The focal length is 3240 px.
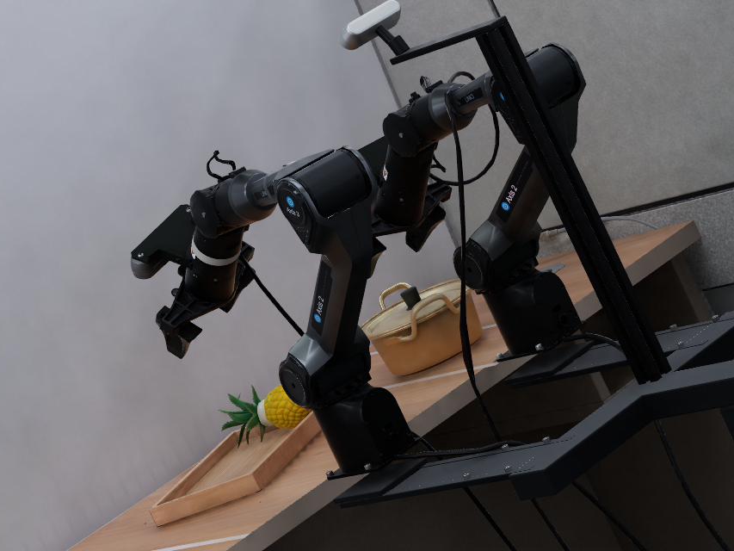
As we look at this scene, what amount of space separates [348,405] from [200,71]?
79.2 centimetres

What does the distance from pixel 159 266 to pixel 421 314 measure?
1.476 ft

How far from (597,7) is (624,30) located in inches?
1.90

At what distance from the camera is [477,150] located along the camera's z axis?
14.893 ft

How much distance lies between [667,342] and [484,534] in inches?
30.98

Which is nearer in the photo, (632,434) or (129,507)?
(632,434)

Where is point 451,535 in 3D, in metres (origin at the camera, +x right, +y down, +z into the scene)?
(0.116, 0.358, 4.459)

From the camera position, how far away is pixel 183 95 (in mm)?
4343

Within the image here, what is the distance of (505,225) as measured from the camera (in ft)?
12.69

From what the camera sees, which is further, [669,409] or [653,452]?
[653,452]

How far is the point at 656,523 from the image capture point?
4.58 m

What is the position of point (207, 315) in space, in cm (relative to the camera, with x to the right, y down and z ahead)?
(-21.3, 5.3, 433.6)

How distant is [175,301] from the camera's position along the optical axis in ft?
12.67

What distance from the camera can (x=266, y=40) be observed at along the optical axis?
14.580 ft

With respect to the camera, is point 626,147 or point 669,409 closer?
point 669,409

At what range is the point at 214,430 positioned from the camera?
170.26 inches

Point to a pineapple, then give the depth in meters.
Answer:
(282, 405), 4.137 meters

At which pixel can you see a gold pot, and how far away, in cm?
(427,344), 416.6 cm

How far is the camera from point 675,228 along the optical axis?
169.82 inches
